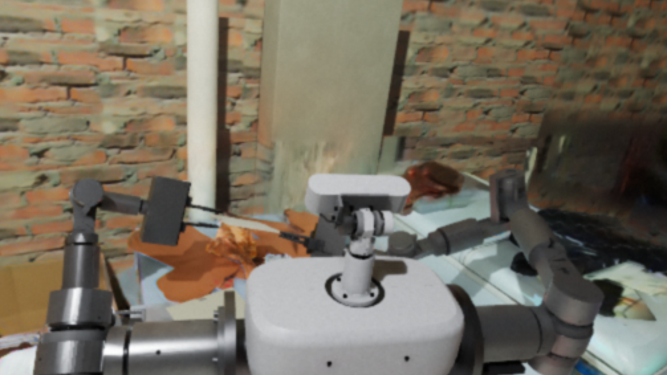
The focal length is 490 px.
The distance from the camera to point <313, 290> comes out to 72 cm.
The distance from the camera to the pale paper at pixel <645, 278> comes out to 142 cm.
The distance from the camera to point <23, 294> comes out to 168 cm.
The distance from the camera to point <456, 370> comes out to 79 cm.
